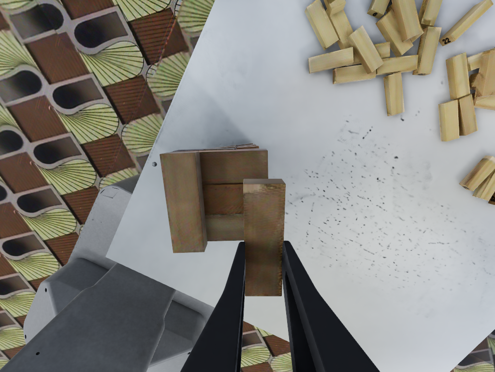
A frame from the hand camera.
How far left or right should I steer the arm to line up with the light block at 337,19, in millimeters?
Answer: 97 mm right
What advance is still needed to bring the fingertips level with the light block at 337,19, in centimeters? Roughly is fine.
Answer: 25 cm
